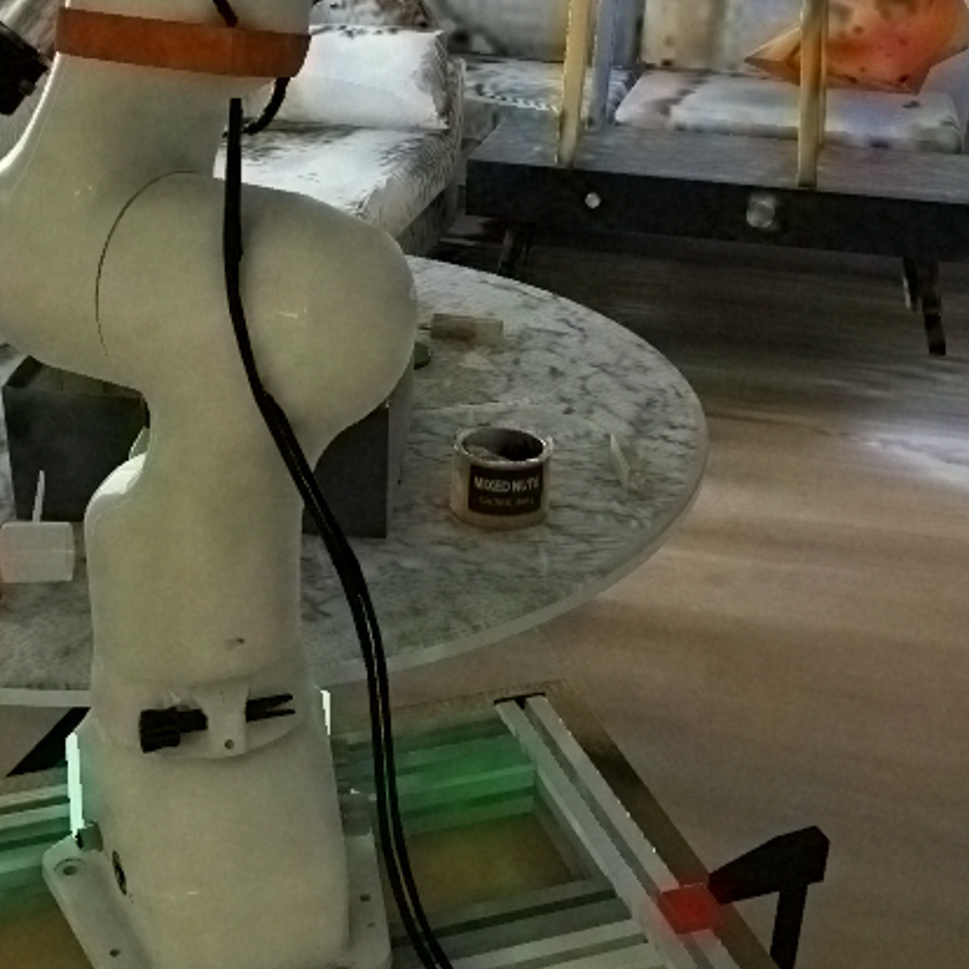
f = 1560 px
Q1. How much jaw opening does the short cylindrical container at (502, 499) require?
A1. 0.08m

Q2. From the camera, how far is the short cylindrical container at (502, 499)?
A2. 1.29m

